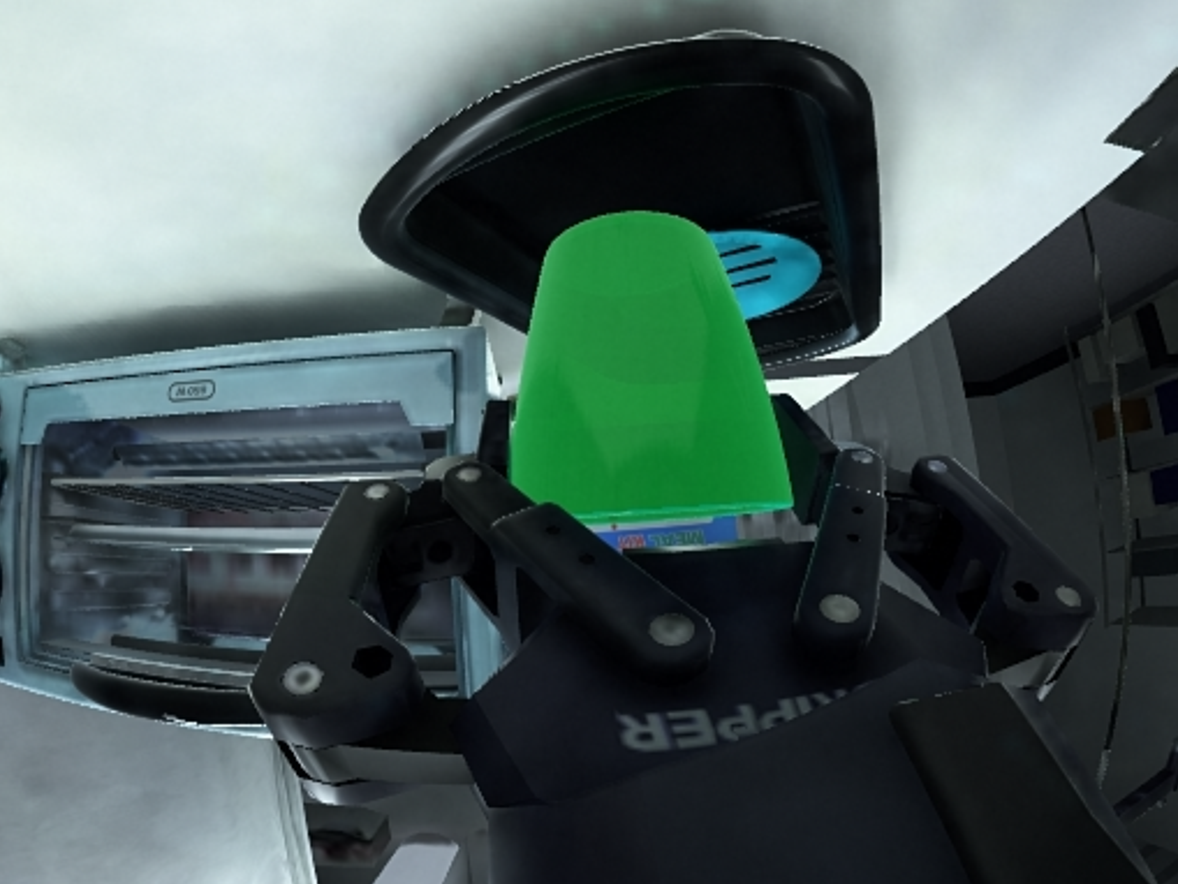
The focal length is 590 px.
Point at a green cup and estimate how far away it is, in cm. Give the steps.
Location: (656, 299)
Opposite edges: (521, 376), (756, 357)
Size in the image = √((756 - 521)² + (376 - 357)²) = 236 px
True size ≈ 5.9 cm
Distance from the camera = focal length × true size / size in the image = 590 × 5.9 / 236 = 14.8 cm
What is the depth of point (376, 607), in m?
0.094
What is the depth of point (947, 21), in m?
0.113
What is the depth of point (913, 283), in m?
0.283
